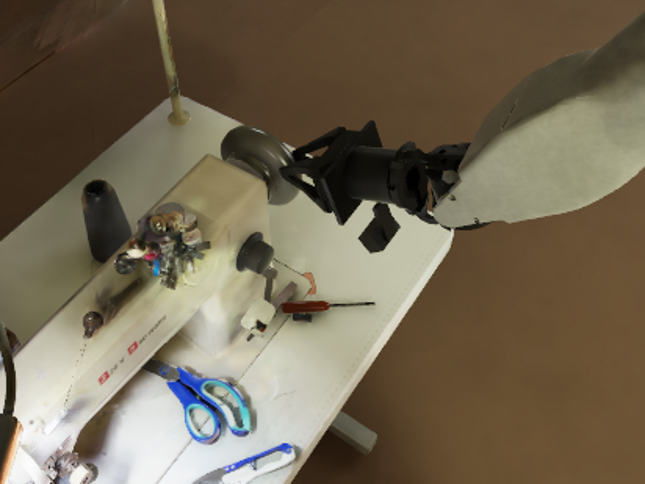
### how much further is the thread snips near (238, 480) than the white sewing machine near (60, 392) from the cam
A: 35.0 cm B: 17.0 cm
B: 17.0 cm

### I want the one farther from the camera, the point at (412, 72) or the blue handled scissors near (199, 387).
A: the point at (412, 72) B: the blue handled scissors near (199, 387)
A: the point at (412, 72)

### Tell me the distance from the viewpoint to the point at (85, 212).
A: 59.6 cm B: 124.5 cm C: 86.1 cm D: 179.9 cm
C: 86.1 cm

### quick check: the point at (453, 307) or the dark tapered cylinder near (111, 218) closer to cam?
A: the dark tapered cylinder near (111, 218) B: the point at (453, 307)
A: the dark tapered cylinder near (111, 218)

